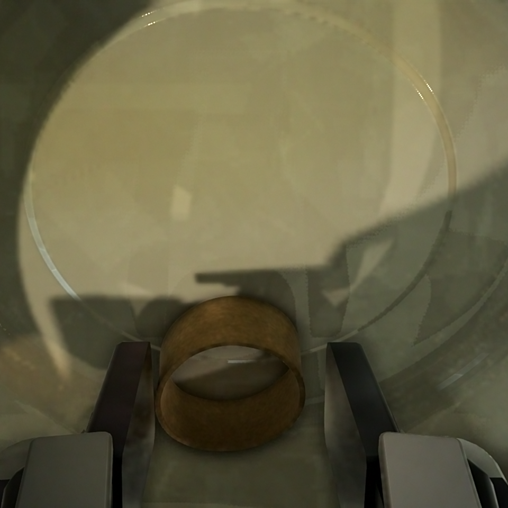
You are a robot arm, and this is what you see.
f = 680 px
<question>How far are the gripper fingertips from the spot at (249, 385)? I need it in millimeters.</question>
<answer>Estimated at 14 mm.</answer>
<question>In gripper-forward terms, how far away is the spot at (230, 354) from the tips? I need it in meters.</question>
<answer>Still 0.009 m.</answer>
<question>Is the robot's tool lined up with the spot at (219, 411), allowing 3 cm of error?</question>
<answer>yes</answer>
